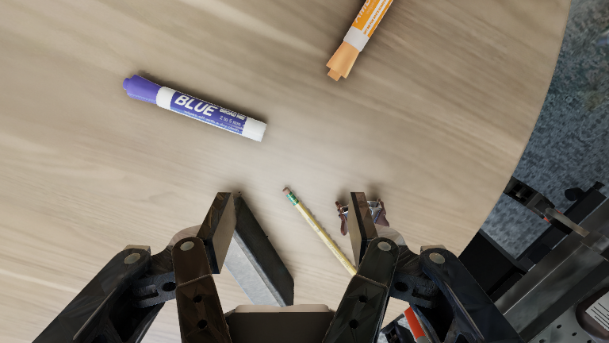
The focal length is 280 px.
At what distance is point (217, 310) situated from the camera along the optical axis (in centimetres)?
8.1

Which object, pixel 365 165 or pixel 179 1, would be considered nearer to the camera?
pixel 179 1

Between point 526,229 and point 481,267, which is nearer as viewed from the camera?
point 481,267

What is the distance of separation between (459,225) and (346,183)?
0.457ft

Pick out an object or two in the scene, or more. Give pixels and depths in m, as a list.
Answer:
- yellow pencil (310, 221): 0.292 m
- orange marker (359, 34): 0.216 m
- blue marker (220, 121): 0.239 m

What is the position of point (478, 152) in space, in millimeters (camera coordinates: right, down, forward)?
(172, -19, 276)

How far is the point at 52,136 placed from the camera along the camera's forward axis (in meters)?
0.257

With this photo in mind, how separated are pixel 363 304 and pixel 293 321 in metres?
0.022

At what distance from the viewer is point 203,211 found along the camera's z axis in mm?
292

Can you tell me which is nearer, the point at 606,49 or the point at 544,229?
the point at 606,49

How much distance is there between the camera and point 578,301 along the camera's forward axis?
291 millimetres

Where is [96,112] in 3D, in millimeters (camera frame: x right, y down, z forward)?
(-186, -53, 250)

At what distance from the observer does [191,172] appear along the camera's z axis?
0.275 meters

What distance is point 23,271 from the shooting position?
31.3 centimetres

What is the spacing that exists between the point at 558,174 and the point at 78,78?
147.4cm

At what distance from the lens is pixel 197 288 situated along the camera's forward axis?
8.8 centimetres

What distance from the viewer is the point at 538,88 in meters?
0.254

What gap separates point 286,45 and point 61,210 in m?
0.280
